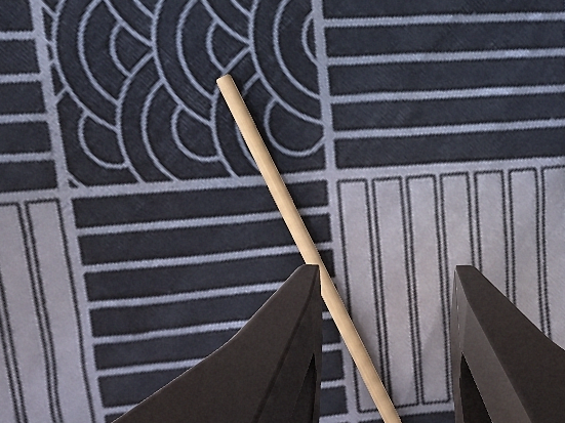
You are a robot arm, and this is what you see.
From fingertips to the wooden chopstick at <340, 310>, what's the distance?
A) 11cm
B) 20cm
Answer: A)
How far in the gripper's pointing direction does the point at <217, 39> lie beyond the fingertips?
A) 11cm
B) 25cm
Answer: A)
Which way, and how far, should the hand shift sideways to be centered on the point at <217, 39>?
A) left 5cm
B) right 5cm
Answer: A)
